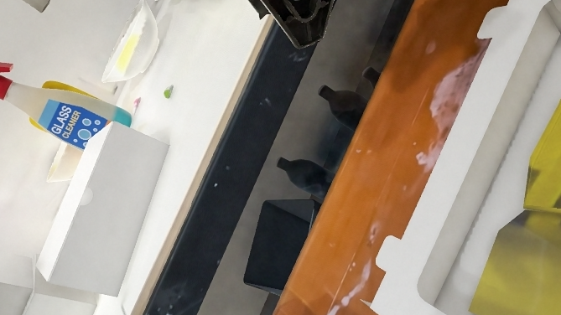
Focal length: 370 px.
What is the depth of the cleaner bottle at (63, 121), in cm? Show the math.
Actual span ≈ 7.8 cm
Opposite edges: (57, 138), (74, 92)
Span in the image = sqrt((74 - 57)^2 + (138 - 92)^2) = 49 px
Distance from the camera = focal length * actual span / span in the image = 370 * 7.8 / 49 = 58.9 cm
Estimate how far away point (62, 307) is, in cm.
37.3
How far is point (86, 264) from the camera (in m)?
0.34
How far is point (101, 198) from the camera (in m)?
0.35
